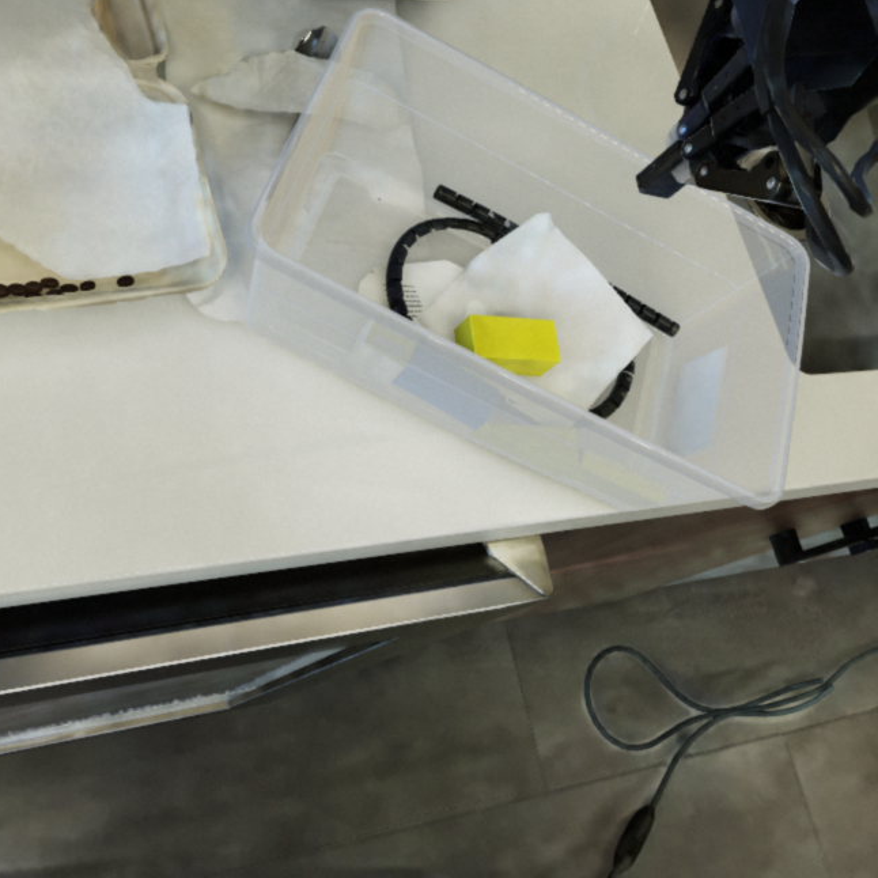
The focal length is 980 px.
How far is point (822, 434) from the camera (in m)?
0.728
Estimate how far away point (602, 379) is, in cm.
65.9
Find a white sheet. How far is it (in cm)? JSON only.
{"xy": [83, 199], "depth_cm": 56.6}
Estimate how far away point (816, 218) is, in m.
0.291
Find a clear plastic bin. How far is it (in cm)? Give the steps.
Pixel: (420, 112)
Endpoints: (281, 151), (795, 408)
Apparent size = √((795 − 281)² + (408 − 151)²) = 575 px
Real size ≈ 33.4 cm
Depth = focal length × real size ÷ apparent size = 980 × 33.4 ÷ 575 = 56.9 cm
